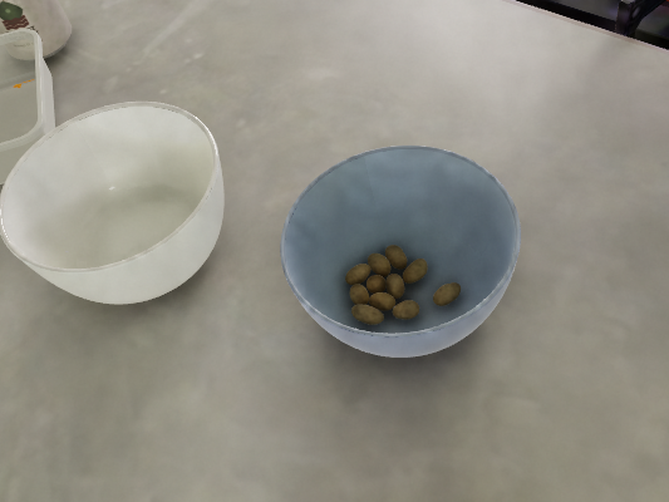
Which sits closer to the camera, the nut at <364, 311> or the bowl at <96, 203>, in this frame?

The nut

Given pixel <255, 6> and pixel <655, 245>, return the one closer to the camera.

Pixel <655, 245>

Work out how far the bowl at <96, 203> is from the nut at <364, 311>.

0.244 meters

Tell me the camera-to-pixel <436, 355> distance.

0.514 meters

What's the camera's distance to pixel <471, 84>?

0.661 meters

